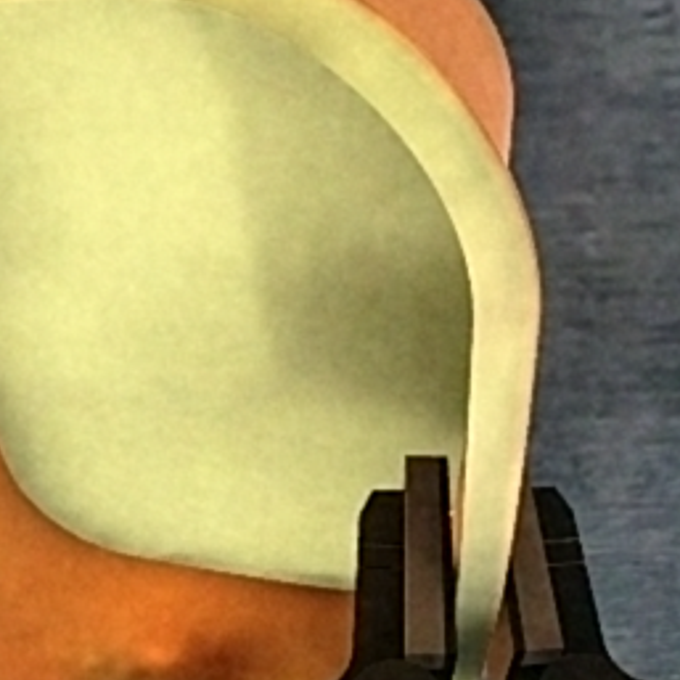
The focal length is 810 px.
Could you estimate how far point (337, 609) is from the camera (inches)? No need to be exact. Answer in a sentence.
Seen from the camera, point (337, 609) lies at a depth of 7 inches.
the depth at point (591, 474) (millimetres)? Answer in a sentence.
The range from the camera to point (591, 474) is 161 millimetres.
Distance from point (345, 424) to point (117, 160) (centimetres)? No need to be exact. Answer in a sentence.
Going straight from point (117, 160) to point (345, 424) covers 7 centimetres.
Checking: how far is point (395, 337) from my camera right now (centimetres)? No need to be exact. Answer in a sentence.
From the lens, point (395, 337) is about 14 centimetres away.
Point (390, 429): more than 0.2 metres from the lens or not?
no
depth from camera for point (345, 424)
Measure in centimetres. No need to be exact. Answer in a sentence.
The camera is separated from point (345, 424) by 16 centimetres.
